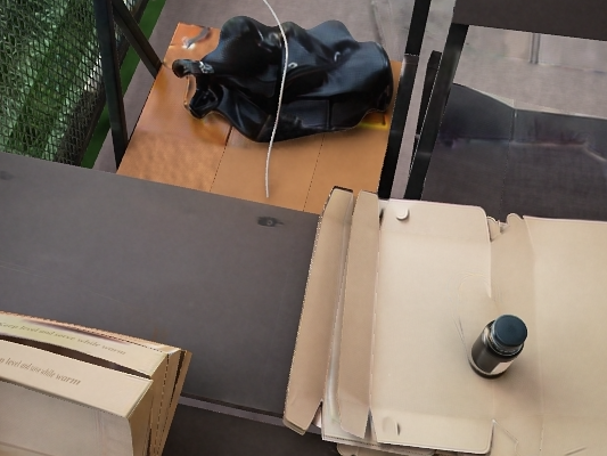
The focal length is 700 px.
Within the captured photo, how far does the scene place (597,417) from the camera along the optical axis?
69.0 centimetres

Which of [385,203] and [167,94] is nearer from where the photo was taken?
[385,203]

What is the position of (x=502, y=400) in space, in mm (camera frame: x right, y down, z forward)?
(199, 173, 704)

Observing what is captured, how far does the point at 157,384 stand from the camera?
1.944ft

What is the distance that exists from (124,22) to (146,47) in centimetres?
11.1

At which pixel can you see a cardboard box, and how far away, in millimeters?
(292,425), 673 millimeters

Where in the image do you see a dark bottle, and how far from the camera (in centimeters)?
[485,355], 68.4 centimeters

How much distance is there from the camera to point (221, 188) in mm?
1120

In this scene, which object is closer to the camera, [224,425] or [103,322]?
[224,425]

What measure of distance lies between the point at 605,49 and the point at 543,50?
15.5 cm

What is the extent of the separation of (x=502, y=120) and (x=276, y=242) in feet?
1.893

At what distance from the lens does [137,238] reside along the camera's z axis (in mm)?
809

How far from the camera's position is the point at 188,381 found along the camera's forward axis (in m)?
0.732

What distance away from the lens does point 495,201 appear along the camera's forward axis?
1124 mm

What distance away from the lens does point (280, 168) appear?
1.137 metres

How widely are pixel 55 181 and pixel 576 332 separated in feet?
2.035

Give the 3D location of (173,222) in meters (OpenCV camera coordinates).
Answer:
(-0.153, -0.006, 0.819)

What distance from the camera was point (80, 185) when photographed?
84.3 centimetres

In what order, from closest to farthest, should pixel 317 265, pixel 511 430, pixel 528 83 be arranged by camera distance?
pixel 511 430 < pixel 317 265 < pixel 528 83
